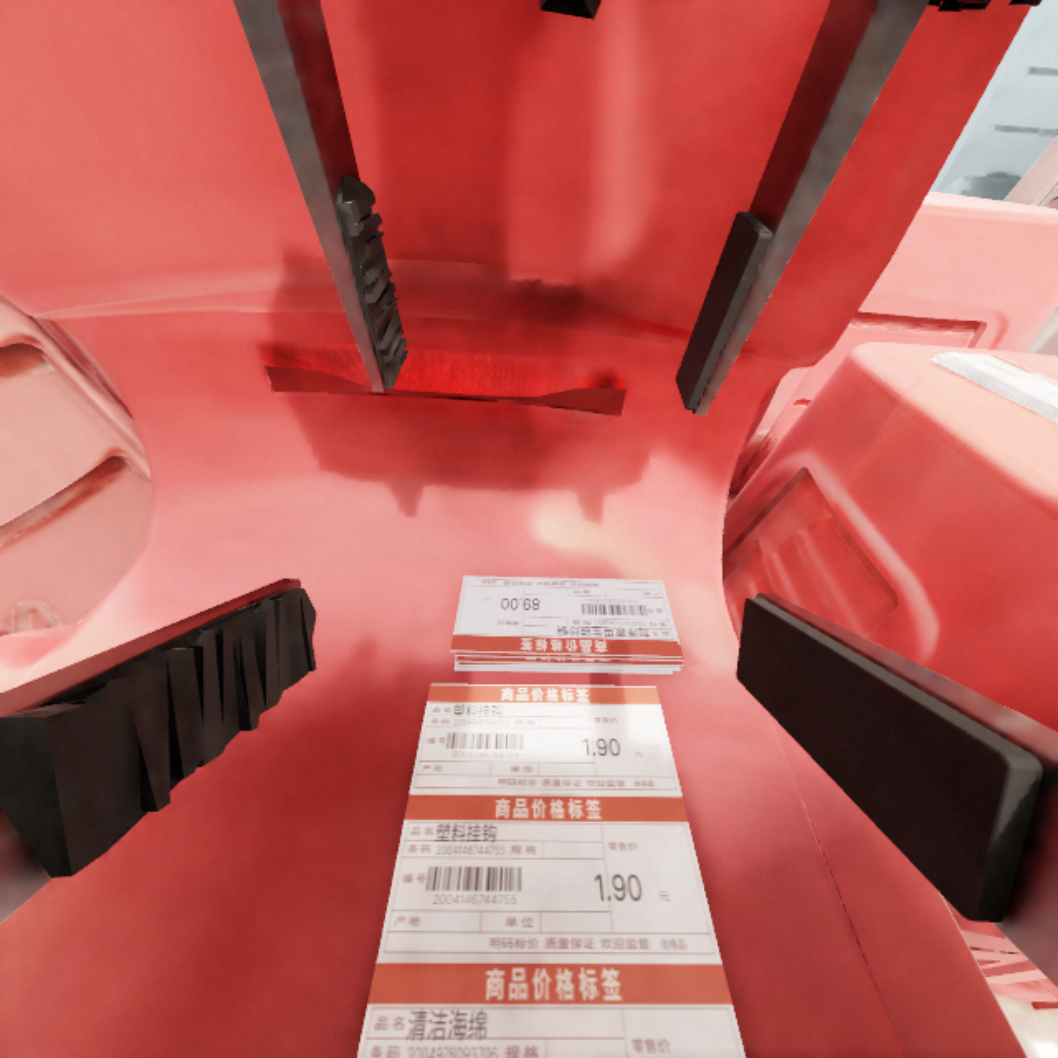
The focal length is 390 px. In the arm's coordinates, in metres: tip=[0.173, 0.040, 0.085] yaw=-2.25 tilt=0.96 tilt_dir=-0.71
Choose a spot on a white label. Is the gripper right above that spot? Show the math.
White label: at (604, 619)
Spot straight below the gripper: (514, 749)
Offset right in the picture ~ 0.036 m
Offset up in the picture ~ 0.048 m
Picture right, in the arm's axes = (cos(yaw), sin(yaw)) = (cos(-2.25), sin(-2.25)) = (-0.628, -0.778)
Picture up, in the arm's axes = (-sin(yaw), cos(yaw)) = (0.778, -0.628)
Move = offset right * picture right + offset up * picture up = 0.036 * (-0.628, -0.778) + 0.048 * (0.778, -0.628) = (0.015, -0.058) m
Goal = tip + move = (0.173, 0.040) + (0.015, -0.058) = (0.188, -0.018) m
Distance to move = sqrt(0.015**2 + (-0.058)**2) = 0.060 m
Lined up (within 0.02 m)? 0.060 >= 0.02, so no
